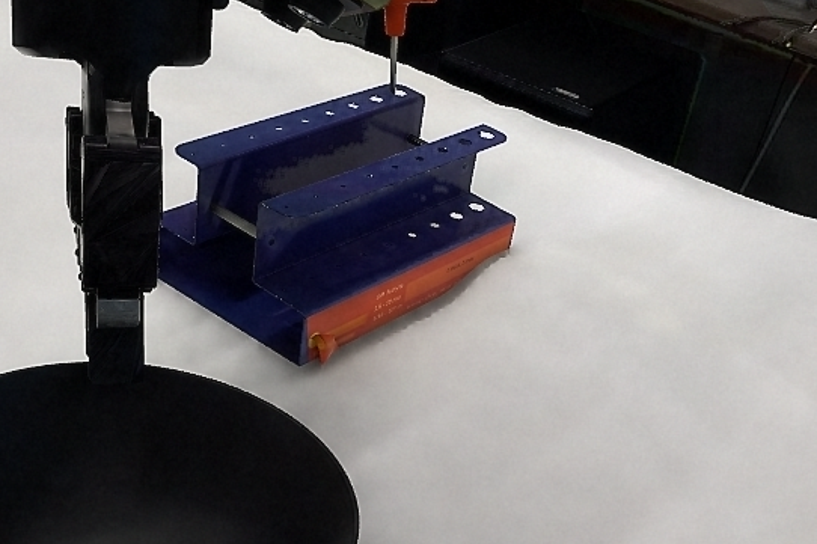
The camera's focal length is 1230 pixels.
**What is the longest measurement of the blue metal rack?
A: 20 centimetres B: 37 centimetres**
A

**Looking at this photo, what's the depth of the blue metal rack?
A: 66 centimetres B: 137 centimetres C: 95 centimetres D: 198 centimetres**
A

